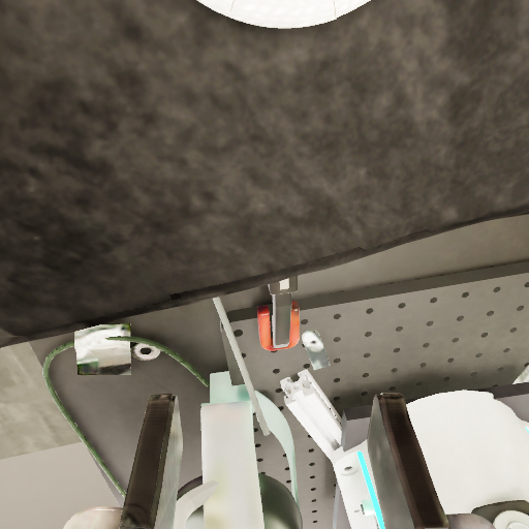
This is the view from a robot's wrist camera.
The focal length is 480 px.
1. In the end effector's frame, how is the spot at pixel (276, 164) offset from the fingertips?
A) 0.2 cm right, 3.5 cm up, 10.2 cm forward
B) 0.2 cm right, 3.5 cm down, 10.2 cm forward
A
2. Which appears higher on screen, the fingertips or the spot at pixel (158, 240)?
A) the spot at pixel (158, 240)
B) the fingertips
A
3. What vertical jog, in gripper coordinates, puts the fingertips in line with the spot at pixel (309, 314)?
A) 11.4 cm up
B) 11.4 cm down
B
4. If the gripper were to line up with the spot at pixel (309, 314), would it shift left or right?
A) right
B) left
A
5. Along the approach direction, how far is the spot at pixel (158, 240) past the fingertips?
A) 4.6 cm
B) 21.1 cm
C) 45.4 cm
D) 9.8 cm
D
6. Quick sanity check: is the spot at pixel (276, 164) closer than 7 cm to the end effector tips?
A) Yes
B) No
B
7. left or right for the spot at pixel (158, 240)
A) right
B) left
B
